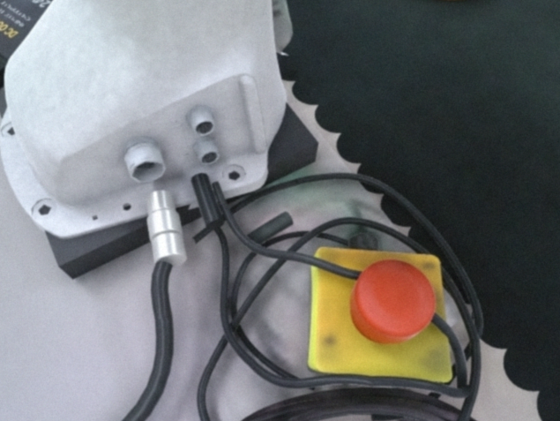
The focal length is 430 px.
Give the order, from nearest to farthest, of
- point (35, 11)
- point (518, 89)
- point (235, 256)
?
point (235, 256) < point (35, 11) < point (518, 89)

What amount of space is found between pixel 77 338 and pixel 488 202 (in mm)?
328

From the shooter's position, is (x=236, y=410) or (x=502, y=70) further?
(x=502, y=70)

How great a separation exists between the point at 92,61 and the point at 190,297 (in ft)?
0.525

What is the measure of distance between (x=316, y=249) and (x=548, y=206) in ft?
0.653

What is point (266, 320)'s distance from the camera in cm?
29.0

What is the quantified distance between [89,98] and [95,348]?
6.23 inches

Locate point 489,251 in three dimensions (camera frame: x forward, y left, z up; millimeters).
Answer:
(338, -160, -32)

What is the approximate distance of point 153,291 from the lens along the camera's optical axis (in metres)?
0.254

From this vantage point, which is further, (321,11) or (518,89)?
(321,11)

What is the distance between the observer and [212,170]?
1.017 feet

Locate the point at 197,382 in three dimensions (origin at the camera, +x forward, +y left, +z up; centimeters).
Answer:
(26.8, 5.2, -10.9)

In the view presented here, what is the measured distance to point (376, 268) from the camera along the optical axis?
8.53 inches

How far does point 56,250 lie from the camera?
0.279 m

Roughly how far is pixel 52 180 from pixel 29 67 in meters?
0.068

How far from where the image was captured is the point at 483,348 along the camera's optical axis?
11.87 inches

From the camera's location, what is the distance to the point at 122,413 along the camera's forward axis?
10.14 inches

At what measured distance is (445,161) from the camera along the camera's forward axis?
0.378m

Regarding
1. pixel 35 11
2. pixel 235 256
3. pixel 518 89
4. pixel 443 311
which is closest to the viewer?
pixel 443 311

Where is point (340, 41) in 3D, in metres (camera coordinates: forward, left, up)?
(0.448, -0.061, 0.172)

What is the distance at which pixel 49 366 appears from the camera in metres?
0.269

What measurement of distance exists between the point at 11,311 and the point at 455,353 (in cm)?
28.4

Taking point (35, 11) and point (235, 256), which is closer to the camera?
point (235, 256)
